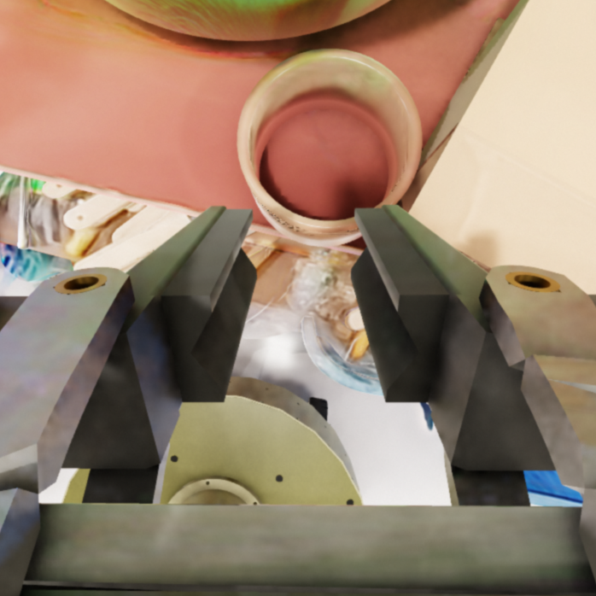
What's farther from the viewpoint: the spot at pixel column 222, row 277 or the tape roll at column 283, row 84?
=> Between the spot at pixel column 222, row 277 and the tape roll at column 283, row 84, the greater distance from the camera belongs to the tape roll at column 283, row 84.
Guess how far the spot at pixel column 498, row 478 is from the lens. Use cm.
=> From the viewpoint of this photo, the spot at pixel column 498, row 478 is 5.4 cm away.
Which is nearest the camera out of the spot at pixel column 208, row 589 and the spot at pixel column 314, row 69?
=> Comparing how far the spot at pixel column 208, row 589 and the spot at pixel column 314, row 69 are from the camera, the nearer is the spot at pixel column 208, row 589.
